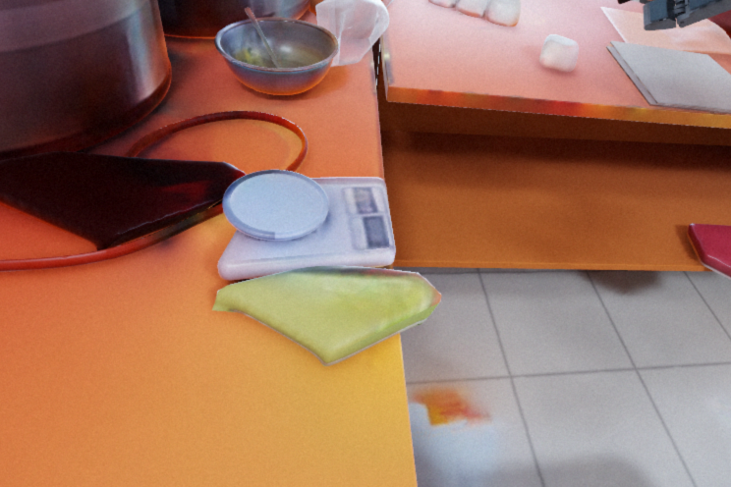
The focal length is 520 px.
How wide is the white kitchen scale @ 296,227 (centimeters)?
18.2

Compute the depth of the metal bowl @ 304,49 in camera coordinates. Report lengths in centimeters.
94.0

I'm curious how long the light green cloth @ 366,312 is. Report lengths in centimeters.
18.6

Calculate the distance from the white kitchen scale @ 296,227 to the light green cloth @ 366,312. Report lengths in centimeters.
13.3

